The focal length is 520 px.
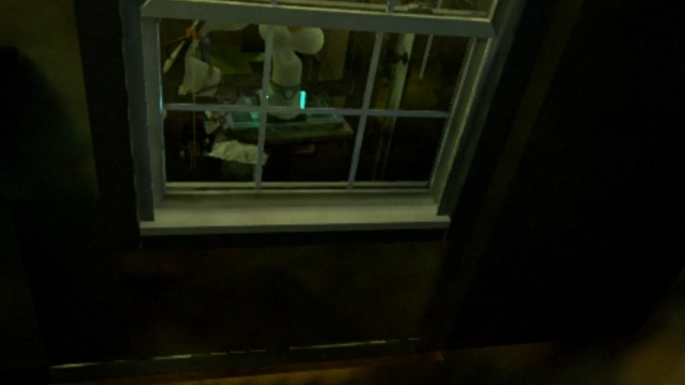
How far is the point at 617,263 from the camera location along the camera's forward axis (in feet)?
6.976

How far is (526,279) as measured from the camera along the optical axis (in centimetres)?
207.3

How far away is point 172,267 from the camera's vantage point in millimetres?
1659

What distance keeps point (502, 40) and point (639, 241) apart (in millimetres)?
1240

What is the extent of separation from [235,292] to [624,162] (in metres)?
1.388

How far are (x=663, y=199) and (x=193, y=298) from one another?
171.5 centimetres

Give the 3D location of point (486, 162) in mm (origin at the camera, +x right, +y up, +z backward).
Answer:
(404, 91, -1473)

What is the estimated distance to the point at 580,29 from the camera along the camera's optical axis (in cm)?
140.7

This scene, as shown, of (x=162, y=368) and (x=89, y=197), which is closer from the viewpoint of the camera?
(x=89, y=197)

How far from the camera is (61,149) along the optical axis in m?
1.318

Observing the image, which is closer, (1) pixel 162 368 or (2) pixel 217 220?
(2) pixel 217 220

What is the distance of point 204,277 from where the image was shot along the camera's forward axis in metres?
1.716

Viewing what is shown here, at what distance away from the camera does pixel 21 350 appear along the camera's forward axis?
5.766ft

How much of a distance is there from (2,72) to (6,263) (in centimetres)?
63.0

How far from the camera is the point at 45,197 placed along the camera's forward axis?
4.595 feet

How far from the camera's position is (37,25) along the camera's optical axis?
1111 millimetres

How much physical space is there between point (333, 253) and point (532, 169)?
711 millimetres

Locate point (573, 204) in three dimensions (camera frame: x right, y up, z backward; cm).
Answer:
(80.9, -3.5, -185.5)

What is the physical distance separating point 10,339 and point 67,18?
1.151 metres

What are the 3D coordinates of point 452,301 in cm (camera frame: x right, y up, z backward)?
(42.1, -40.9, -206.5)
